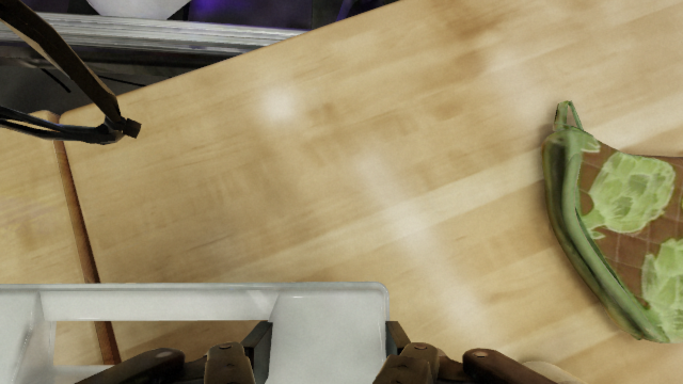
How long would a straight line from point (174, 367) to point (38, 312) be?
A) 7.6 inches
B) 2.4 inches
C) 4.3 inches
C
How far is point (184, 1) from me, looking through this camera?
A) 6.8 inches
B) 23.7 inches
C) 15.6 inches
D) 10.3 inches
C
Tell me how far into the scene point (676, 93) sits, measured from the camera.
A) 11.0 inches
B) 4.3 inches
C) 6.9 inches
A
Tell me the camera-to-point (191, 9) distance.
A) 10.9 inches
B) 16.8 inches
B
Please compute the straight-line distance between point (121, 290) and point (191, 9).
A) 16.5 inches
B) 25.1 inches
A
